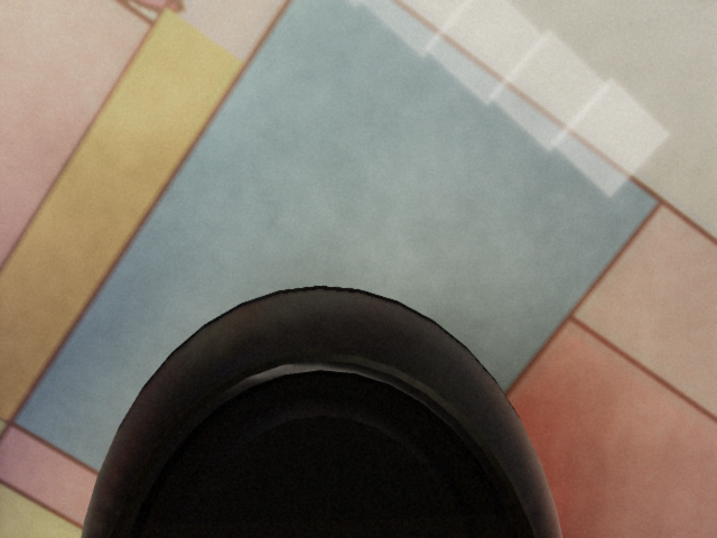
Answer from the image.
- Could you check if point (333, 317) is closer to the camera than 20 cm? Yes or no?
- Yes.
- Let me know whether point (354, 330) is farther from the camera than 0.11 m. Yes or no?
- No.
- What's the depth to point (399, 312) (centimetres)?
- 7 cm.
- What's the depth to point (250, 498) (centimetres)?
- 7 cm.
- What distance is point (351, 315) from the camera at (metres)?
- 0.07 m.
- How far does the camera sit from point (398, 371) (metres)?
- 0.07 m.
